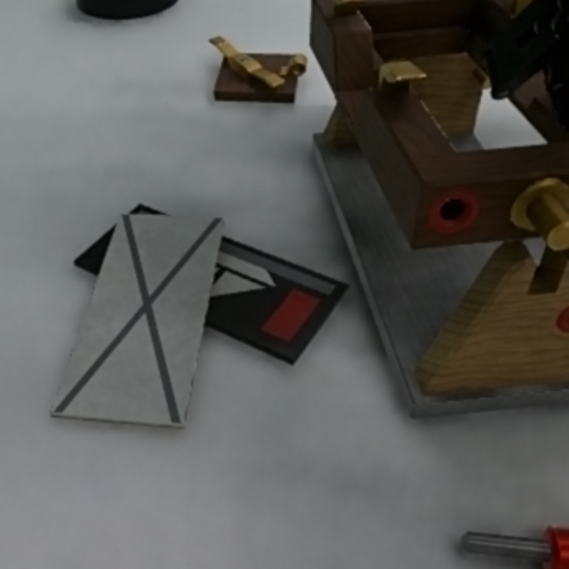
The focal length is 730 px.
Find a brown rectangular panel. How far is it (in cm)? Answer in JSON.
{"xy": [283, 74], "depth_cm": 48.7}
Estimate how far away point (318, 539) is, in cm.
25.5
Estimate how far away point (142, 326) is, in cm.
32.7
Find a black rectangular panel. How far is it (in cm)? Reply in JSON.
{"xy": [248, 277], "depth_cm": 35.0}
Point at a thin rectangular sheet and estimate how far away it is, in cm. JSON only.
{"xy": [143, 308], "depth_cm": 33.5}
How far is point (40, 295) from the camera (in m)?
0.355
